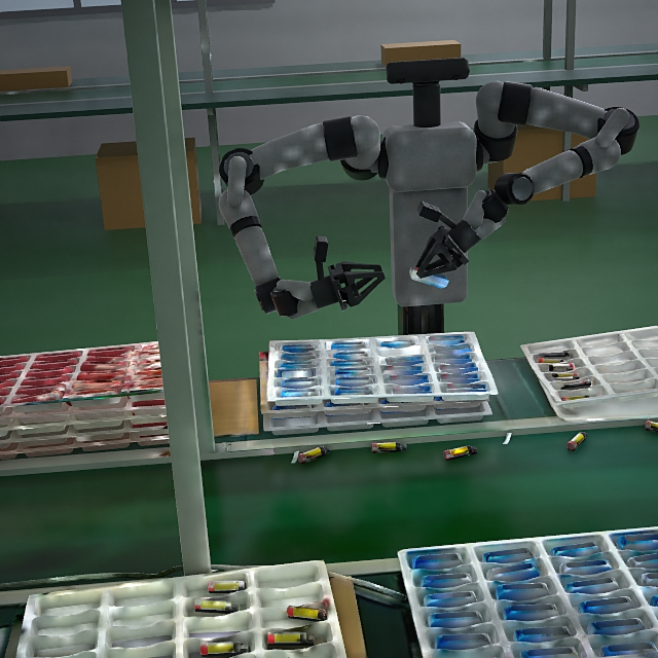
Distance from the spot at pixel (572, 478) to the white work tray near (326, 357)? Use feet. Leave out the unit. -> 2.0
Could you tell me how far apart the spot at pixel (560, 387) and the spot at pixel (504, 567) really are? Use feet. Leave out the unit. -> 2.2
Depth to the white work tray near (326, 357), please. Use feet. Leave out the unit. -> 7.9
